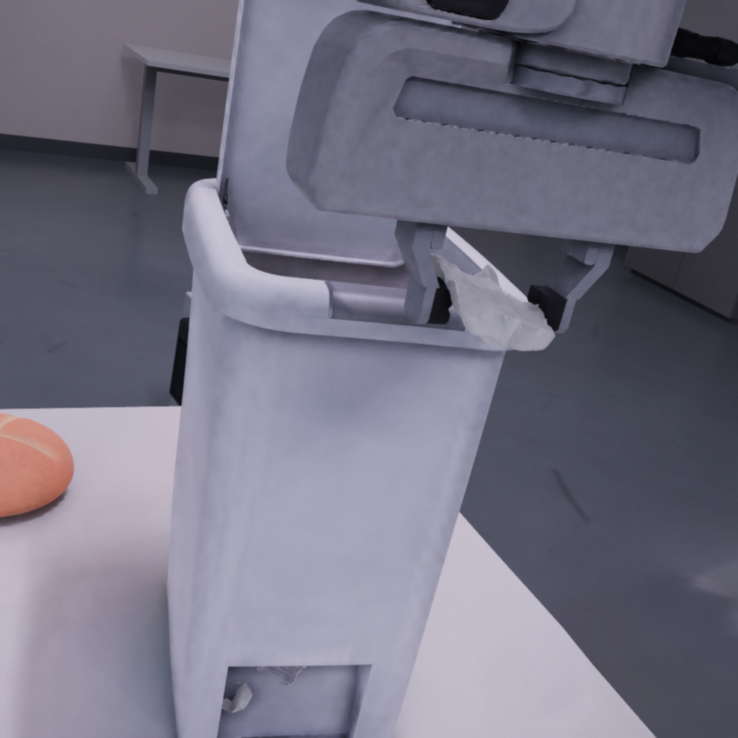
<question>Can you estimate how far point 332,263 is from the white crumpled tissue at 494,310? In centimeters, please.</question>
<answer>35.3</answer>
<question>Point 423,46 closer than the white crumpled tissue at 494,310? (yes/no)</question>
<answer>Yes.</answer>
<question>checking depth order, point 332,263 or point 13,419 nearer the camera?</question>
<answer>point 332,263</answer>
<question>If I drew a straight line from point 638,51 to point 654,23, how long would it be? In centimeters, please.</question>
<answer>1.1</answer>
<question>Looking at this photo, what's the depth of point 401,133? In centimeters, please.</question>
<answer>33.5</answer>
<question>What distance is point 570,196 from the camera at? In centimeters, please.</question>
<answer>37.1</answer>
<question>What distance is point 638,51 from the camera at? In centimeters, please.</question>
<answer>32.6</answer>
